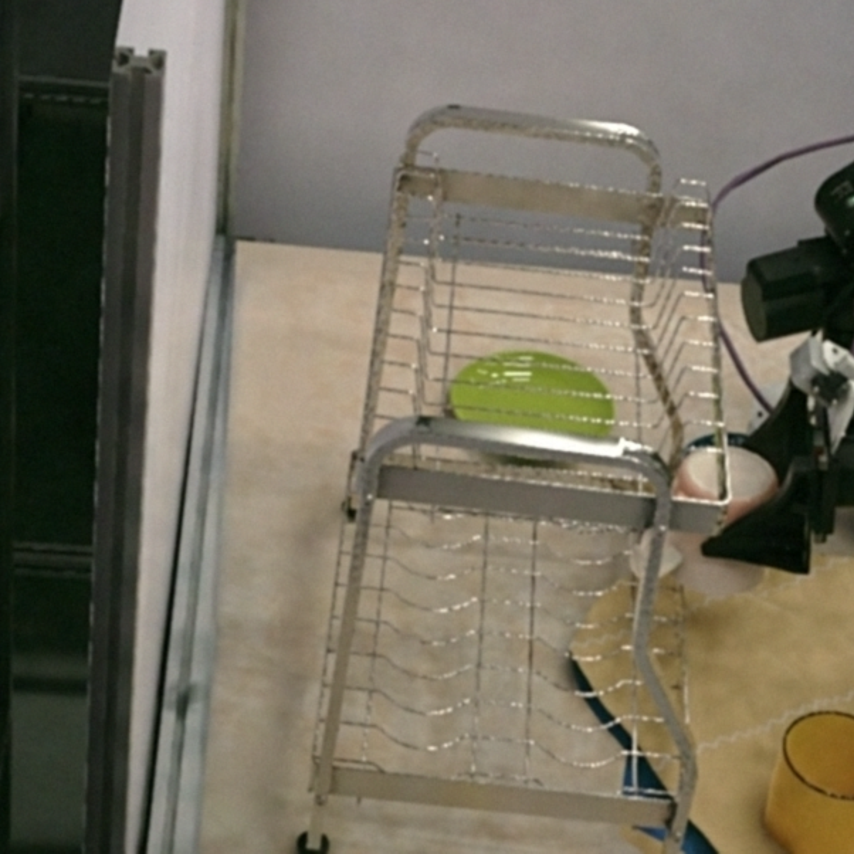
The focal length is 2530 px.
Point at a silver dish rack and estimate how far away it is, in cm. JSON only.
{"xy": [451, 490], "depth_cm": 167.1}
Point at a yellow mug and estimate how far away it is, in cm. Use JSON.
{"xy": [839, 799], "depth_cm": 185.6}
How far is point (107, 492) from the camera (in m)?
1.103
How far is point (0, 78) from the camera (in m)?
2.364
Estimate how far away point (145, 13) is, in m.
1.201
